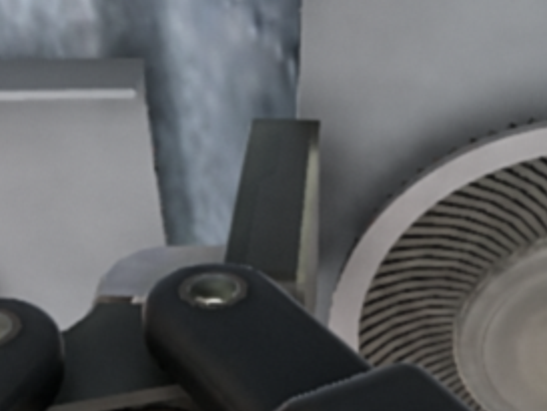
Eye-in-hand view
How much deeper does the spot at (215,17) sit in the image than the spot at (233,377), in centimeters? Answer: approx. 6.1 cm
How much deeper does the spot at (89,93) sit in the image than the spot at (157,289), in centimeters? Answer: approx. 4.5 cm
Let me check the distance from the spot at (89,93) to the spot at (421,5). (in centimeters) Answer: approx. 4.2 cm
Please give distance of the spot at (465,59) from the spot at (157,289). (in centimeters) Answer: approx. 5.2 cm
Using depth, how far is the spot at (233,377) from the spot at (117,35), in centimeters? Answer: approx. 7.4 cm
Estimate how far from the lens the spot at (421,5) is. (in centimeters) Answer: approx. 15.0 cm
